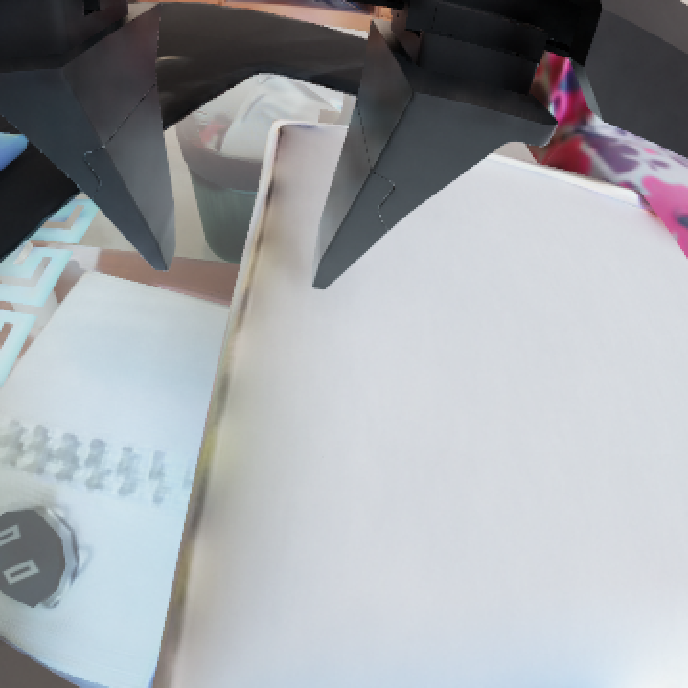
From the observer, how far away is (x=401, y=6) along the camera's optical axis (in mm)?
72

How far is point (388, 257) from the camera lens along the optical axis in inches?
6.30

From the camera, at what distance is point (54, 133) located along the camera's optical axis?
6.7 cm

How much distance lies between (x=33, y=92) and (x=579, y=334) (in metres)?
0.175

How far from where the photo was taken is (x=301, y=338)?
0.435 ft

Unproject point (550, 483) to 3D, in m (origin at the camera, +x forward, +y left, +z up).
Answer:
(0.117, -0.059, -0.039)

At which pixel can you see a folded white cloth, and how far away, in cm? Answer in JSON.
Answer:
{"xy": [439, 633], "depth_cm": 8.9}

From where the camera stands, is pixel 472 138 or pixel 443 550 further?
pixel 443 550

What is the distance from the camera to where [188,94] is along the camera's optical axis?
0.796 feet

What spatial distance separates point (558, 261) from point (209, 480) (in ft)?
0.525

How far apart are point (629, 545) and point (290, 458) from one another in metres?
0.102

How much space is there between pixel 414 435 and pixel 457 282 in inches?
2.49

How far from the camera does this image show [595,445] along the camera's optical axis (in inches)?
5.02

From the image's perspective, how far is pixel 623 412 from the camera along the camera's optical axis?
138 millimetres

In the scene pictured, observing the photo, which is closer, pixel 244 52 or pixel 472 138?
pixel 472 138

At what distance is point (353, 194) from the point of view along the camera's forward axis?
3.62 inches

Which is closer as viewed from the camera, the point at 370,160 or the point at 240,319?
the point at 370,160

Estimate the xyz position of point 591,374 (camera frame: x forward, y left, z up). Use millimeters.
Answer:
(145, -86, -11)
